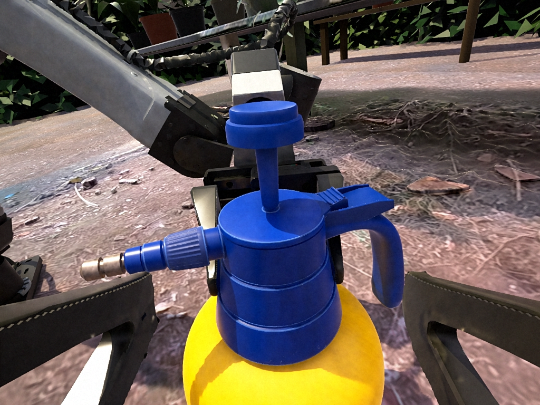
* **the flat brown debris at (430, 186) depth (from camera):** 23.1 inches.
* **camera range to the spot at pixel (58, 312):** 1.7 inches.
* **distance the flat brown debris at (430, 186) to the spot at pixel (383, 361):** 20.2 inches.
* **farther item, the spot at pixel (55, 160) vs the spot at pixel (297, 96):** The spot at pixel (55, 160).
* **the spot at pixel (249, 390) depth from viewpoint:** 5.6 inches.
* **the spot at pixel (251, 214) compared to the spot at pixel (270, 63), nearer:** The spot at pixel (251, 214).
